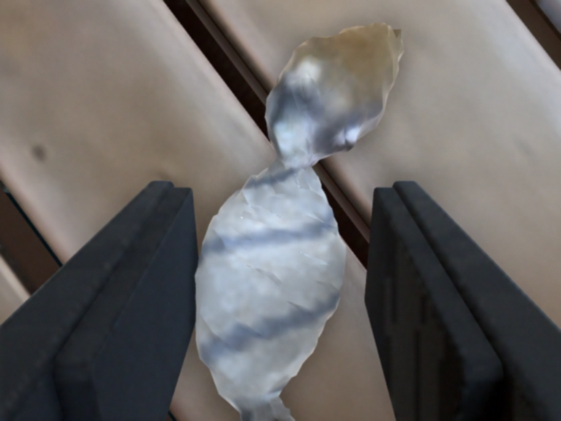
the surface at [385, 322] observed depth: 6.2cm
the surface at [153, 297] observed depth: 5.1cm
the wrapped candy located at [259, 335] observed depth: 6.7cm
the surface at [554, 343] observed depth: 3.6cm
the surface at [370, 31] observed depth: 7.3cm
